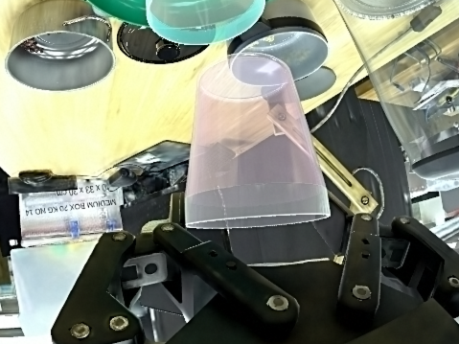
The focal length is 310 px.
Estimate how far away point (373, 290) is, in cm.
7.0
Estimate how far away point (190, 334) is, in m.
0.071
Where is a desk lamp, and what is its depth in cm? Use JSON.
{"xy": [362, 199], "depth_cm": 45.7}
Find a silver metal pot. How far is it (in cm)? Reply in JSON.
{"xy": [70, 63], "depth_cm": 34.7}
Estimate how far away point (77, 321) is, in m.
0.069
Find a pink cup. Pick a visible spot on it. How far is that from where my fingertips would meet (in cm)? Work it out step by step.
Where the fingertips would meet: at (249, 200), depth ≈ 17.1 cm
Pink cup: at (260, 131), depth ≈ 12.7 cm
Forward = object depth - fingertip depth = 12.7 - 17.1 = -4.4 cm
Right of the fingertips ≈ -0.4 cm
Down from the fingertips ≈ -3.2 cm
Total distance = sqrt(forward^2 + right^2 + down^2) = sqrt((-4.4)^2 + (-0.4)^2 + (-3.2)^2) = 5.5 cm
